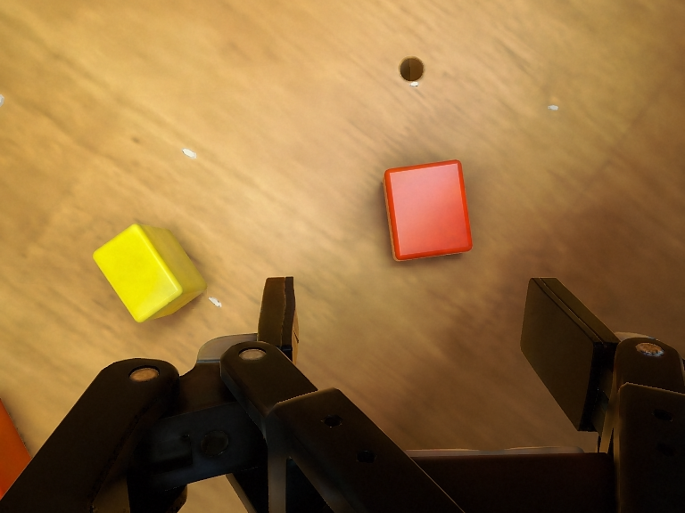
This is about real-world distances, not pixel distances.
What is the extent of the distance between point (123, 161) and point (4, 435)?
0.110 meters

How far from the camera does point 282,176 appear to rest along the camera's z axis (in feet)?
0.811

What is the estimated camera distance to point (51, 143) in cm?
24.8

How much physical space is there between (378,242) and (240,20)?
10.1 centimetres

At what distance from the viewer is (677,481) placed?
0.271 ft

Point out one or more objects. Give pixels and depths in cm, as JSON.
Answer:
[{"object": "small red block", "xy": [424, 218], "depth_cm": 22.9}, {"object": "yellow block", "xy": [134, 253], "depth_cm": 21.0}]

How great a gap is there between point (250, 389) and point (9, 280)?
18.1cm

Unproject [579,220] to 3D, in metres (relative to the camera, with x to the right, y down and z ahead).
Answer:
(0.090, -0.014, 0.246)

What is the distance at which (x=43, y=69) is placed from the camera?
24.9 centimetres

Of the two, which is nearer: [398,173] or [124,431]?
[124,431]

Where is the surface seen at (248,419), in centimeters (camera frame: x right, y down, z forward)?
(-1.7, 2.9, 11.6)

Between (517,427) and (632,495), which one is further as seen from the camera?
(517,427)

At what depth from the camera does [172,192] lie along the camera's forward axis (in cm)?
24.8

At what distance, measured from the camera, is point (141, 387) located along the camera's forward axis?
0.350ft

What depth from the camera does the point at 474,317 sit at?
246 millimetres

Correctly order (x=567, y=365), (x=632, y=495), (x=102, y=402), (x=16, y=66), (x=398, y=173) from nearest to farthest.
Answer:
(x=632, y=495) → (x=102, y=402) → (x=567, y=365) → (x=398, y=173) → (x=16, y=66)

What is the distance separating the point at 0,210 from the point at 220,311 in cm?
9.4

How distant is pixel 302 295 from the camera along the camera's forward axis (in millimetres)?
247
